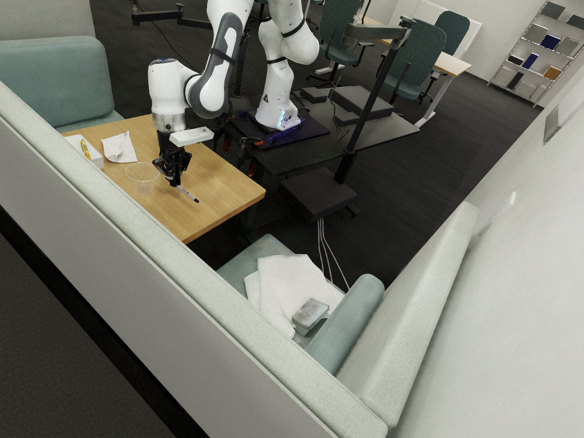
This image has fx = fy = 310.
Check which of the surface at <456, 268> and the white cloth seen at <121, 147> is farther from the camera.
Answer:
white cloth seen at <121, 147>
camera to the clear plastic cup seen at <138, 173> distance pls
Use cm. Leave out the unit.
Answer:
100.2
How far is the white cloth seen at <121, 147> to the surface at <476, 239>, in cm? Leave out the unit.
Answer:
122.2
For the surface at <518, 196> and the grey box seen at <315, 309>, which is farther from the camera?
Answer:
grey box seen at <315, 309>
